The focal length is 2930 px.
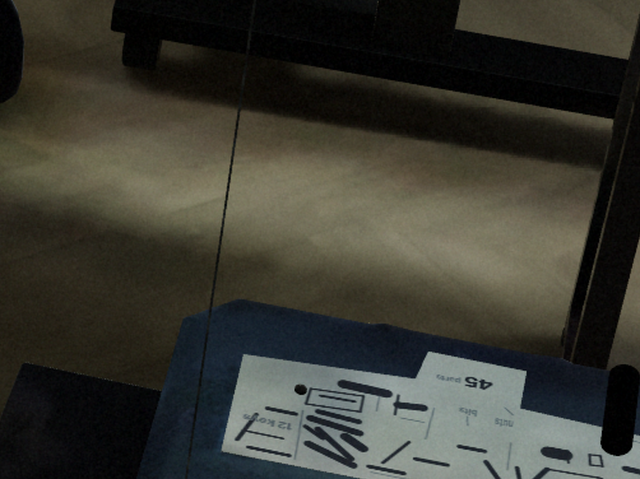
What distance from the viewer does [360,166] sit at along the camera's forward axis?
9.618ft

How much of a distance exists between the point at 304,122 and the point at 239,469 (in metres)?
1.199

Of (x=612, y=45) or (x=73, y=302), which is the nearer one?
(x=73, y=302)

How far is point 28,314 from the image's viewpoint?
266.8 cm

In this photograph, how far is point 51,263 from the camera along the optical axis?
8.969 ft

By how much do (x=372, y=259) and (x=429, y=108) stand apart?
27.9 centimetres

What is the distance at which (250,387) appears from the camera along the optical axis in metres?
1.875

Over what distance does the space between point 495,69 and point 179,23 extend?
320mm

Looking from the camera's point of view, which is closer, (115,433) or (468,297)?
(115,433)

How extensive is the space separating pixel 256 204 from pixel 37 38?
1.118ft

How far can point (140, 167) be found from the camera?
113.27 inches

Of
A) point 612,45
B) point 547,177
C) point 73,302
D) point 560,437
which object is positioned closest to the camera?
point 560,437

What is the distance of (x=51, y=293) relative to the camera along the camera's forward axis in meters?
2.697

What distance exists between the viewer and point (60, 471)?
6.260 ft

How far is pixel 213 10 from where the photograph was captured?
2948mm

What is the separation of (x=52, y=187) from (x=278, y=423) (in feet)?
3.346

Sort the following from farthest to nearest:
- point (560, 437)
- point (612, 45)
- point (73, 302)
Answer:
point (612, 45), point (73, 302), point (560, 437)

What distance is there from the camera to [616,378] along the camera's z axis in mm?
1659

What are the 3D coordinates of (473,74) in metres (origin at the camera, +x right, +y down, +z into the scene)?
(0.154, -0.165, 2.930)

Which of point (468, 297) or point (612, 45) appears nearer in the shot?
point (468, 297)

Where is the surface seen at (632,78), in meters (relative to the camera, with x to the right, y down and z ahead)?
(0.273, -0.141, 2.550)

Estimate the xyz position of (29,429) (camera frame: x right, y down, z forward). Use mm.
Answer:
(-192, 126, 1937)

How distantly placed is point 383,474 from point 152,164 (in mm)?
1100
